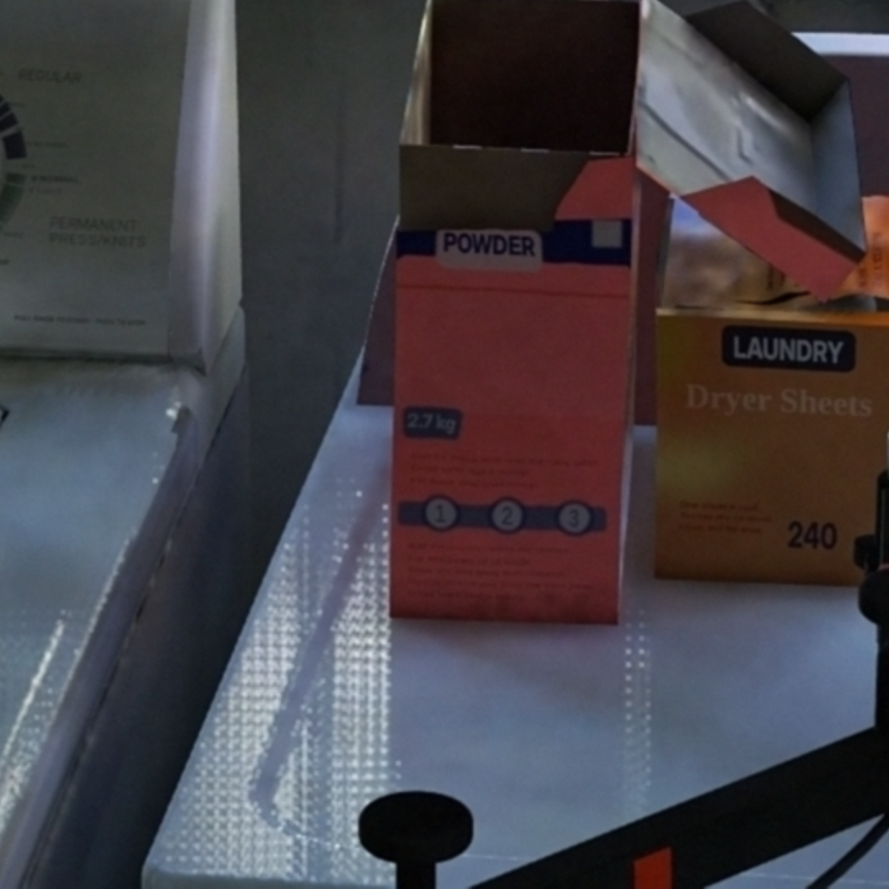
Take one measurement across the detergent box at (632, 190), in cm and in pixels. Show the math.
Real size ≈ 25.3 cm
Endpoints: (625, 540), (636, 0)
Apparent size = √((636 - 625)² + (540 - 0)²) = 540 px
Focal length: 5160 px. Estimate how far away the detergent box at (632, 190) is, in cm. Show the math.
Depth = focal length · real size / apparent size = 5160 · 25.3 / 540 = 241.8 cm
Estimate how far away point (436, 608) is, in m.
2.258
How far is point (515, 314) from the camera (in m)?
2.208
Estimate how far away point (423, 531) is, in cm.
224.6
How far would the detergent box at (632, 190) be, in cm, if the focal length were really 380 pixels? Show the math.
Depth = focal length · real size / apparent size = 380 · 25.3 / 540 = 17.8 cm
